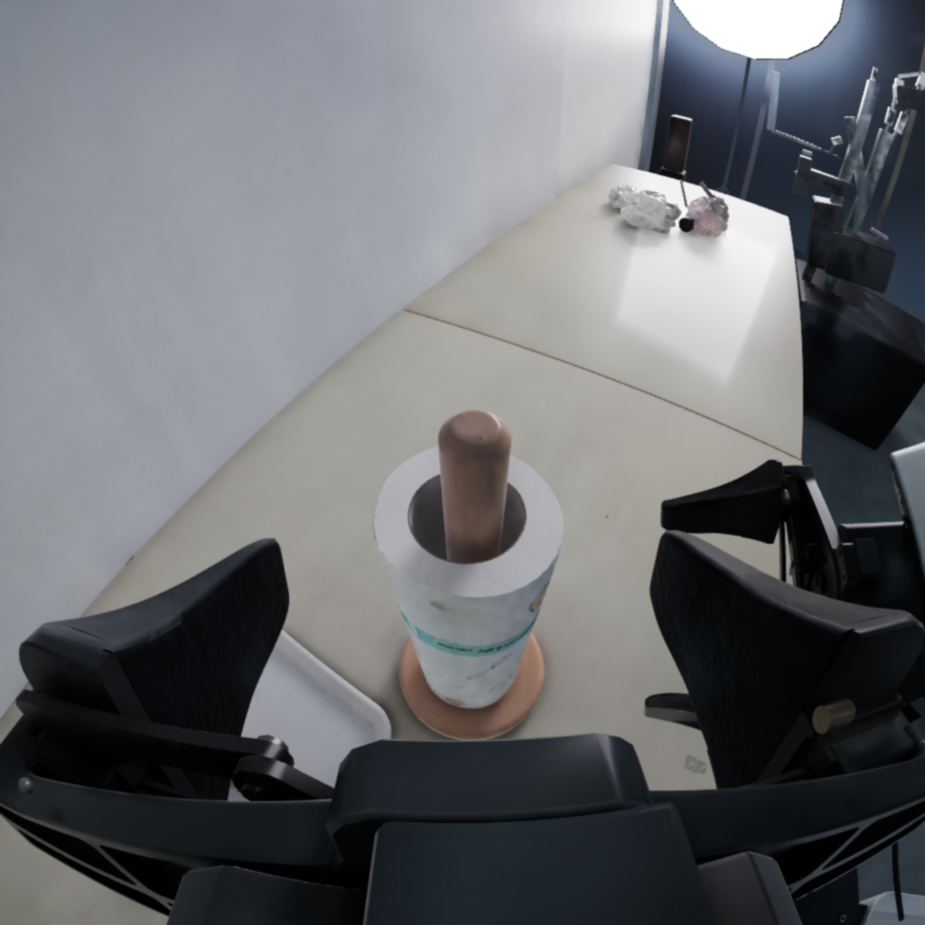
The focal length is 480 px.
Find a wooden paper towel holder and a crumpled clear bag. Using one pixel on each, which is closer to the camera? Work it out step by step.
Wooden paper towel holder: at (469, 501), depth ≈ 17.4 cm
Crumpled clear bag: at (639, 213), depth ≈ 99.9 cm
Depths: 17.4 < 99.9
Closer: wooden paper towel holder
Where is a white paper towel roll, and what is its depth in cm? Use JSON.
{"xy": [465, 620], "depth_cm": 19.5}
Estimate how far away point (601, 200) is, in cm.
116.8
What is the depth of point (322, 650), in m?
0.422
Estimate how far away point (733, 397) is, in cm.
64.0
